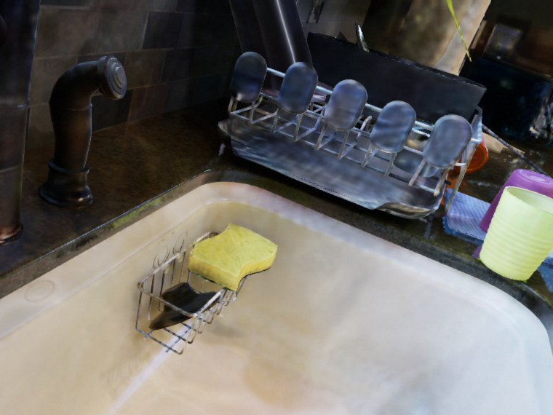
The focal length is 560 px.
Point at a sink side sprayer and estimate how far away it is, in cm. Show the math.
Location: (86, 74)
Endpoints: (53, 206), (97, 61)
Apparent size = √((97 − 53)² + (206 − 61)²) = 152 px
True size ≈ 13.0 cm
Depth = focal length × true size ÷ apparent size = 560 × 13.0 ÷ 152 = 47.9 cm
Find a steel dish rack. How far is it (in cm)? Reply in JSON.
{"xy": [352, 153], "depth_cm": 85.3}
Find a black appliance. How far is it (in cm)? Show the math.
Location: (517, 105)
Endpoints: (505, 136), (529, 69)
Apparent size = √((529 − 505)² + (136 − 69)²) = 71 px
True size ≈ 17.9 cm
Depth = focal length × true size ÷ apparent size = 560 × 17.9 ÷ 71 = 141.2 cm
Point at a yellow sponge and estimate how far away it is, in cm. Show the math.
Location: (241, 255)
Endpoints: (200, 242), (263, 270)
Apparent size = √((263 − 200)² + (270 − 242)²) = 69 px
True size ≈ 8.2 cm
Depth = focal length × true size ÷ apparent size = 560 × 8.2 ÷ 69 = 66.6 cm
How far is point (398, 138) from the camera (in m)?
0.635
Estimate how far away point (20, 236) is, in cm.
43.2
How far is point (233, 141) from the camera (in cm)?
74.7
